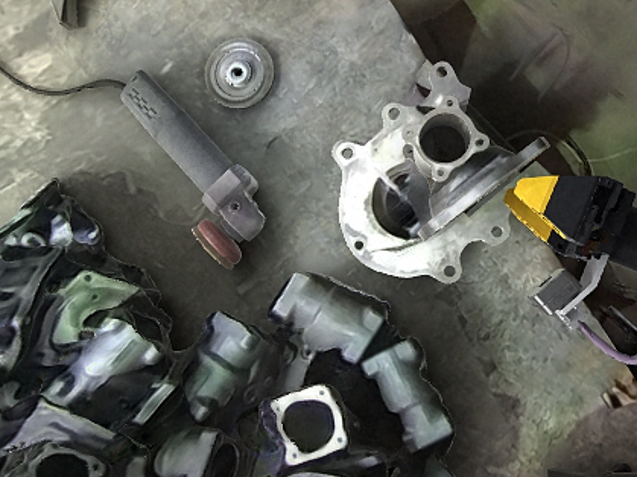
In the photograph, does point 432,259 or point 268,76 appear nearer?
point 432,259

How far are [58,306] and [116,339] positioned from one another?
0.096 metres

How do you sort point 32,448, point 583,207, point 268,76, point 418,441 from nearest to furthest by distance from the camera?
point 583,207, point 32,448, point 418,441, point 268,76

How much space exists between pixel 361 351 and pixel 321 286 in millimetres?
93

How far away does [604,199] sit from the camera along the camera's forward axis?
688mm

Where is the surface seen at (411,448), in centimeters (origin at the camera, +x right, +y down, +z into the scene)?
(11.0, 25.0, 92.0)

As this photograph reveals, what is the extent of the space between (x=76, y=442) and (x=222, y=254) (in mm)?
286

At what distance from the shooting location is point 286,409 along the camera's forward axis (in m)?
0.897

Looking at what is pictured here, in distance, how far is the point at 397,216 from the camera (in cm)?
88.8

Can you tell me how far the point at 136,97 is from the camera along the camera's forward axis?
3.403 feet

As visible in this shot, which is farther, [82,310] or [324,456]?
[82,310]

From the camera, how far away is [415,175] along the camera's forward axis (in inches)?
34.97

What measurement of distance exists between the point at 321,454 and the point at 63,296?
367mm

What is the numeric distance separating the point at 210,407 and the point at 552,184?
47.6cm

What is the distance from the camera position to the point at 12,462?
88.4 centimetres

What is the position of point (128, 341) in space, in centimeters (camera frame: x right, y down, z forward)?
(-22.1, 12.0, 90.1)

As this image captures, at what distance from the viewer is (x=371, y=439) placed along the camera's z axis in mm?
963

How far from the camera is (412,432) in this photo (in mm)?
921

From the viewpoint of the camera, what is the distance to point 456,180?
779mm

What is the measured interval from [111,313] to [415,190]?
0.390 metres

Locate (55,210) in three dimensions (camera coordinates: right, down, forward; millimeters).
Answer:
(-344, -37, 1013)

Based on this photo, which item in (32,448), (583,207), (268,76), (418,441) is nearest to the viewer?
(583,207)

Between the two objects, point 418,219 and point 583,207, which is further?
point 418,219
